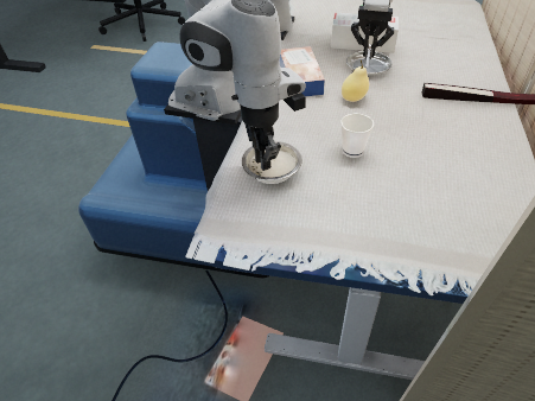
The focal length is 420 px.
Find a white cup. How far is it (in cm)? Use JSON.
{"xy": [357, 140], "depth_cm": 96.0}
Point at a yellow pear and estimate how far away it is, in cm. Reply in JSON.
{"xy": [354, 81], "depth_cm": 112.1}
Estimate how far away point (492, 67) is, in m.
1.306
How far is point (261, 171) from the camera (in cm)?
93.6
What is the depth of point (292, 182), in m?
0.951
